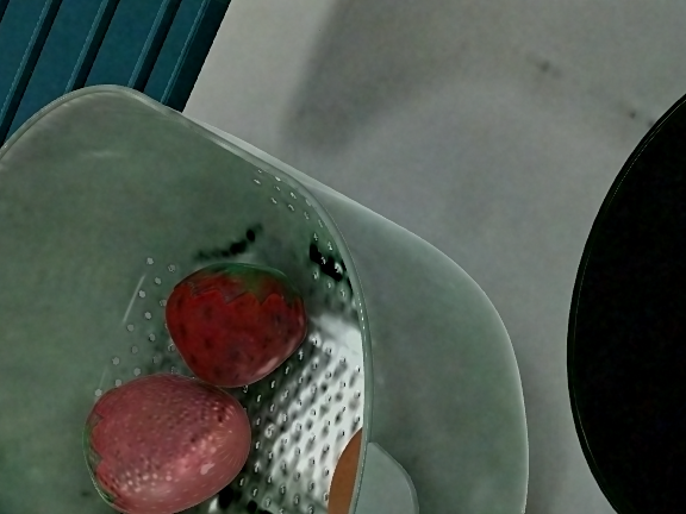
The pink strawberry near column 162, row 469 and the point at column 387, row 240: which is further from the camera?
the pink strawberry near column 162, row 469
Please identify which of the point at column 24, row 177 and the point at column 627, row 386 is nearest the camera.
the point at column 627, row 386
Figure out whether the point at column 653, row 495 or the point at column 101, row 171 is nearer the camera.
the point at column 653, row 495
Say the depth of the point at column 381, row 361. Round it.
approximately 24 inches
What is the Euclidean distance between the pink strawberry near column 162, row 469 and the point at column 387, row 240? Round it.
approximately 6 inches
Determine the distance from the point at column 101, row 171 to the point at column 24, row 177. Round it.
approximately 1 inch
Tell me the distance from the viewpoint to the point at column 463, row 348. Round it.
approximately 25 inches
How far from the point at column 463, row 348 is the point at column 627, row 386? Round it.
approximately 5 inches
